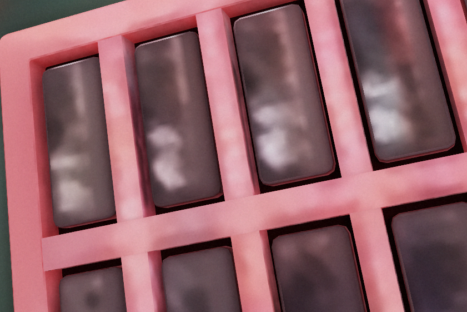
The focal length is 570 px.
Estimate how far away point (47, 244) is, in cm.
37.0
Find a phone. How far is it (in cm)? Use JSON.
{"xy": [275, 98], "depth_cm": 36.2}
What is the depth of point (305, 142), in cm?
35.1
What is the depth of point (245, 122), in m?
0.368
